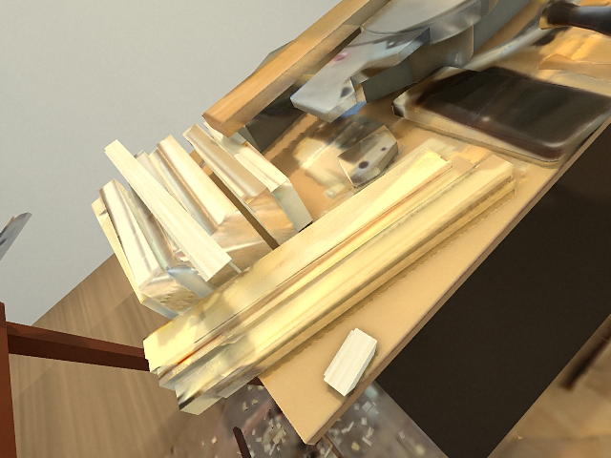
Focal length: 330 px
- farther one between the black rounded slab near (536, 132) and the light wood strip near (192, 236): the black rounded slab
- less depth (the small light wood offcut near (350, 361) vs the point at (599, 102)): the small light wood offcut near (350, 361)
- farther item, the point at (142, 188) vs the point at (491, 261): the point at (491, 261)
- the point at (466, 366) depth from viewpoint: 36in
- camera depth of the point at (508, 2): 17in
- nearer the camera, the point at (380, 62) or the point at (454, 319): the point at (380, 62)
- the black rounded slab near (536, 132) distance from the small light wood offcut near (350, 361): 11in
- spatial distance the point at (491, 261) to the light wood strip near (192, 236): 41in
